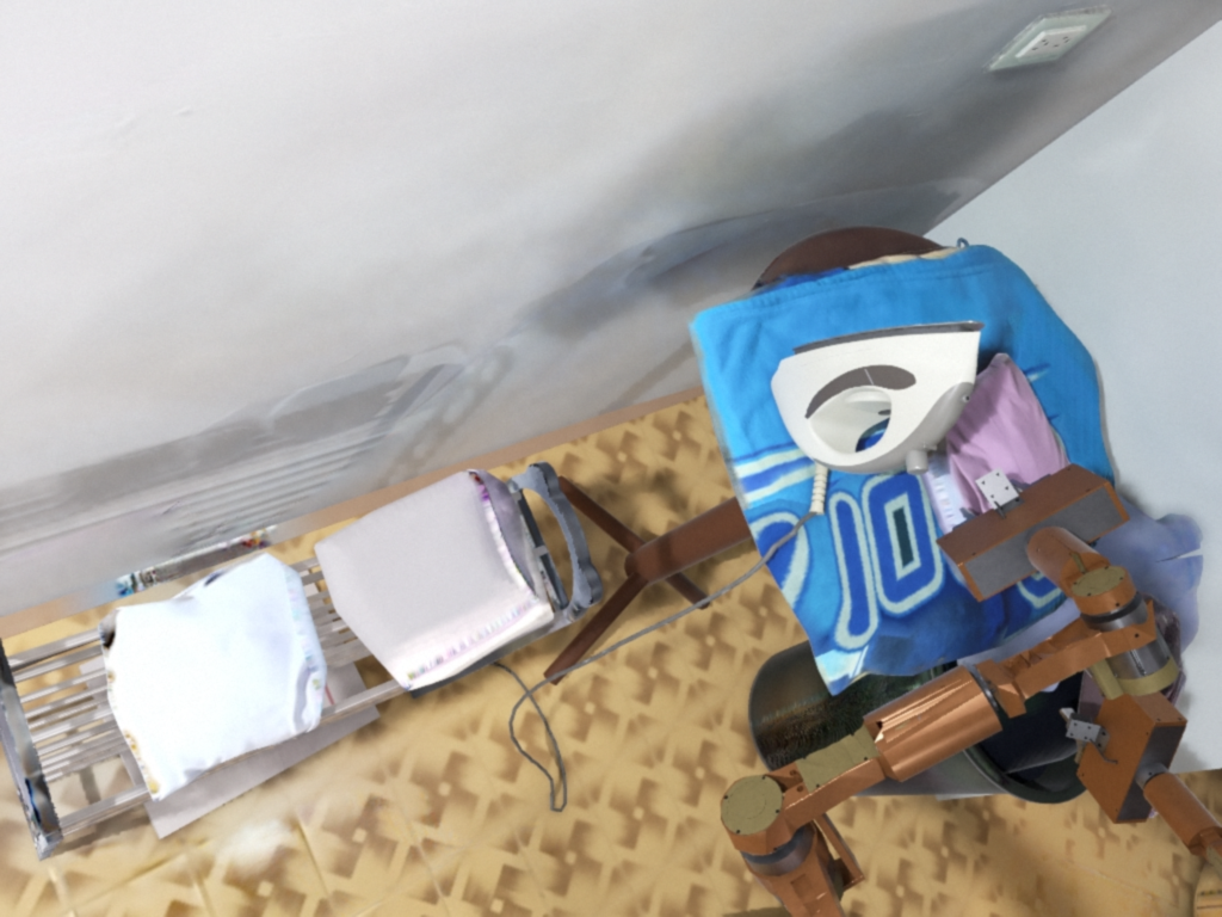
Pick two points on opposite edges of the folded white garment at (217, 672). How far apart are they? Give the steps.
Actual span: about 16.6 cm
Edges: (184, 589), (249, 750)
Span in pixels = sqrt((249 - 184)^2 + (750 - 589)^2) = 174 px
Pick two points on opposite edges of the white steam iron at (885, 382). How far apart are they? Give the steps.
Actual span: about 14.7 cm
Edges: (870, 330), (914, 475)
Span in pixels = sqrt((914 - 870)^2 + (475 - 330)^2) = 152 px
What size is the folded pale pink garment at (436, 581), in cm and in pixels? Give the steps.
Actual span: about 22.5 cm
Edges: (346, 623), (528, 540)
Span in pixels = sqrt((528 - 346)^2 + (623 - 540)^2) = 200 px
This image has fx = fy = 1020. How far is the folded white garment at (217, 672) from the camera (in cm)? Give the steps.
Depth = focal length * actual span / span in pixels = 1020 * 16.6 / 174 = 97.3 cm
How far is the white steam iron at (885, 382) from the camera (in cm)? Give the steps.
Depth = focal length * actual span / span in pixels = 1020 * 14.7 / 152 = 98.6 cm
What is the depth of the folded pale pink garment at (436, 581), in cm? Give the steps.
Depth = focal length * actual span / span in pixels = 1020 * 22.5 / 200 = 114.8 cm
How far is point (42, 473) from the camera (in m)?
1.010
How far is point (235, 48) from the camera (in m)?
0.549
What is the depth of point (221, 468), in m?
1.265
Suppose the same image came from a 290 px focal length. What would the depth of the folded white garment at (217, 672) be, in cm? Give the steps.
Depth = focal length * actual span / span in pixels = 290 * 16.6 / 174 = 27.7 cm
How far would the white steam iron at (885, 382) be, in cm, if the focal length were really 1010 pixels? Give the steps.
Depth = focal length * actual span / span in pixels = 1010 * 14.7 / 152 = 97.7 cm
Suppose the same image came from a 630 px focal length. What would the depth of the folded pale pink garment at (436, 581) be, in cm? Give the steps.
Depth = focal length * actual span / span in pixels = 630 * 22.5 / 200 = 70.9 cm
